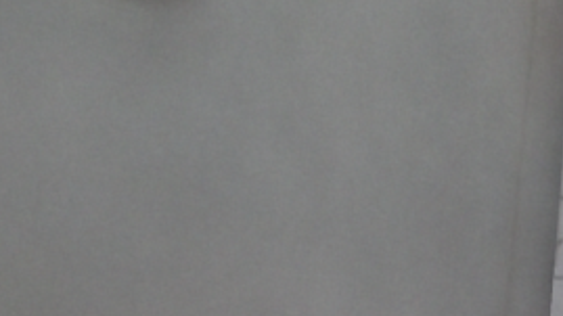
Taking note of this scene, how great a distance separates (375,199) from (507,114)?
0.418ft

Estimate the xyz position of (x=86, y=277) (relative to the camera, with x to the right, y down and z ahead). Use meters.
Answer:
(-0.060, 0.037, 0.285)

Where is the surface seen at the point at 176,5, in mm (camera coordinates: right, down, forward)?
(-36, -53, 317)

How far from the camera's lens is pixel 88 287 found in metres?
0.285

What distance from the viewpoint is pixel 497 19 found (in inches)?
18.66

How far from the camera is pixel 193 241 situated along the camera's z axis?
0.315m

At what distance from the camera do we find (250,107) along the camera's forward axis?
0.339m

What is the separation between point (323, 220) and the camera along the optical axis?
36.4cm

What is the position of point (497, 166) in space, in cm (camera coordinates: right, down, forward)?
(11.6, 0.4, 46.5)

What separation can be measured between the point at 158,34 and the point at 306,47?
74 mm

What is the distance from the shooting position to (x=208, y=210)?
0.321 m

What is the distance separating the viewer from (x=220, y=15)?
0.331 metres

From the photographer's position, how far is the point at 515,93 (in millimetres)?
484

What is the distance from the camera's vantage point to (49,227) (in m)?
0.277

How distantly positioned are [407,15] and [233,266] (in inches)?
6.22

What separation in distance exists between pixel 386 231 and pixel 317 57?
8.5 centimetres
